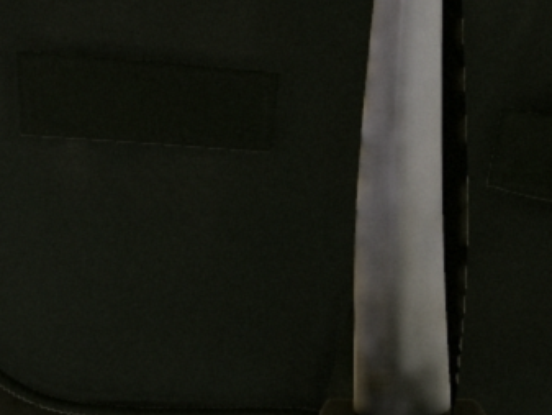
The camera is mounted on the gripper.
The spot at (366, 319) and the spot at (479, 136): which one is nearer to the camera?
spot at (366, 319)

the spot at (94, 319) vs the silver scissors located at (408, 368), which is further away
spot at (94, 319)

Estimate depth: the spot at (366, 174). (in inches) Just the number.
3.4

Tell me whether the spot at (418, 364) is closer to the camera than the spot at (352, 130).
yes

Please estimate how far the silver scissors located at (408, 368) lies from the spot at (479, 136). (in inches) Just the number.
3.1

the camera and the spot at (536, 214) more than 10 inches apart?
no

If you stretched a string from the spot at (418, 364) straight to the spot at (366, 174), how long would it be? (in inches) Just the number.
1.0

